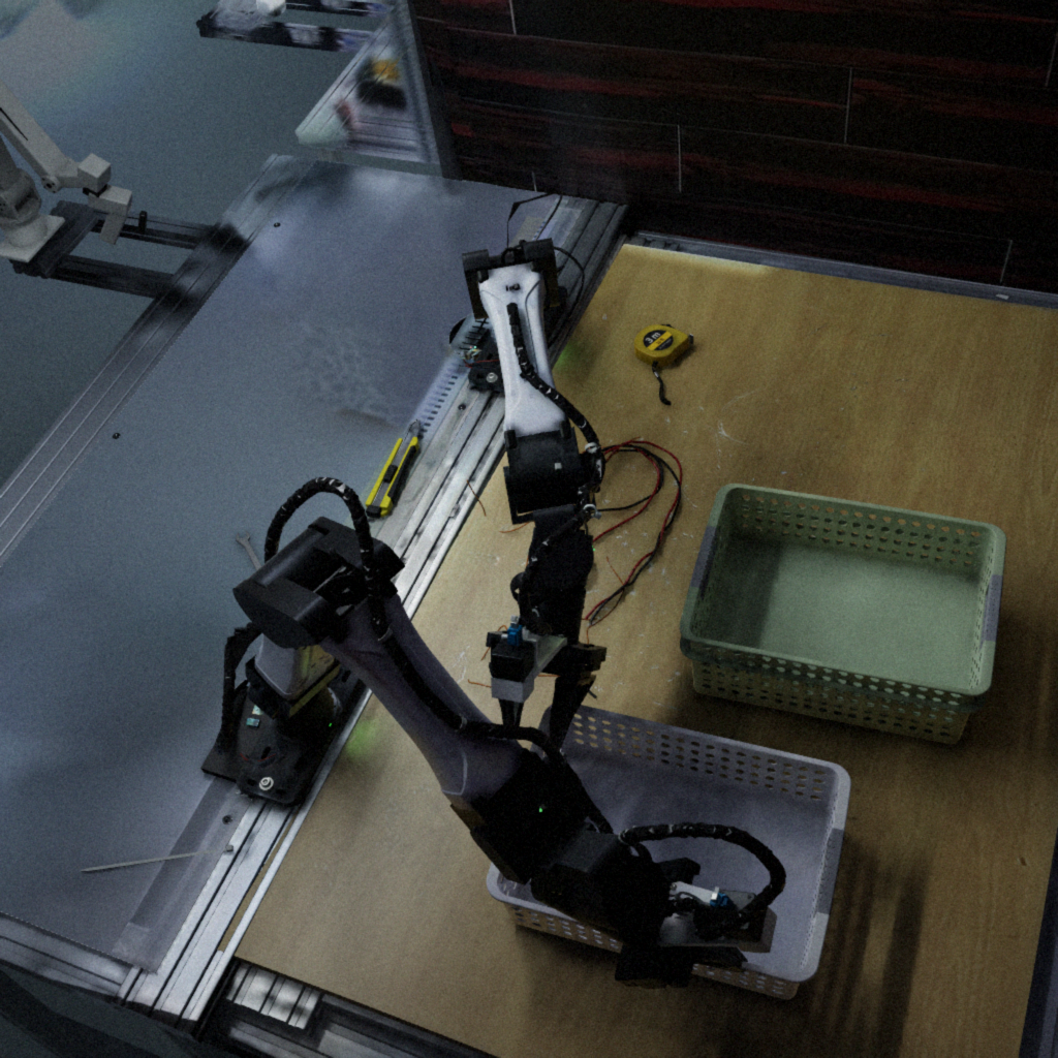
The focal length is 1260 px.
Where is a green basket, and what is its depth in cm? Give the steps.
Location: (857, 596)
Opposite edges: (695, 566), (999, 618)
Size in pixels = √((999 − 695)² + (618 − 566)²) = 308 px
Physical size ≈ 29.5 cm
Depth = focal length × physical size ÷ size in pixels = 1260 × 29.5 ÷ 308 = 120.7 cm
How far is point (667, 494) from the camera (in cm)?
150.1
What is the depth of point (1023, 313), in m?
1.61
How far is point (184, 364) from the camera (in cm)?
173.9
